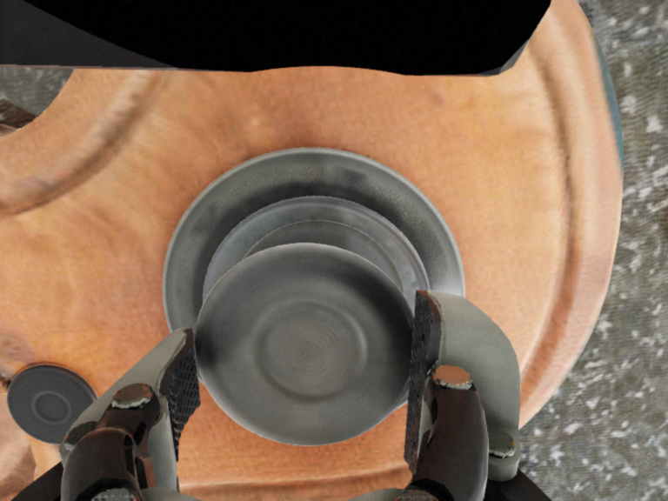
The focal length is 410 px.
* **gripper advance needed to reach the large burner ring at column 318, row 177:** 4.5 centimetres
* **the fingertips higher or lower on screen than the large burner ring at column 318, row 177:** lower
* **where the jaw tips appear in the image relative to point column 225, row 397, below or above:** above
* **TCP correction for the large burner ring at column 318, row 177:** right: 0.3 centimetres; up: 4.8 centimetres
